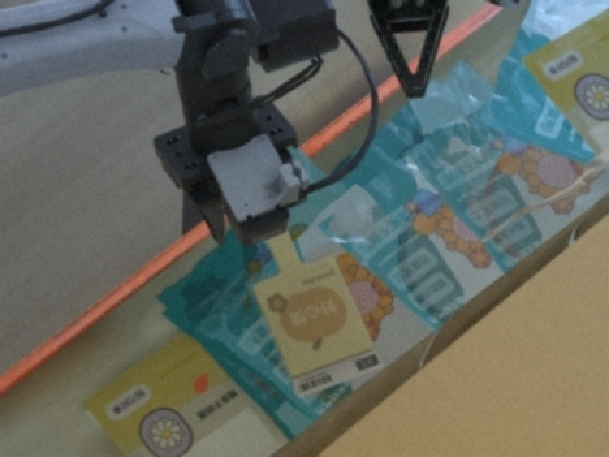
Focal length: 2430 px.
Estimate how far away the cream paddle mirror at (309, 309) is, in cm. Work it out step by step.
Actual size ≈ 8.2 cm
Opposite edges: (266, 329), (353, 290)
Apparent size = sqrt((353 - 266)^2 + (329 - 290)^2) = 95 px
Depth = focal length * actual size / apparent size = 2430 * 8.2 / 95 = 209.7 cm
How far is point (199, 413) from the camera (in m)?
2.031
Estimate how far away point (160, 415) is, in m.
2.026
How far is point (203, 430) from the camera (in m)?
2.026
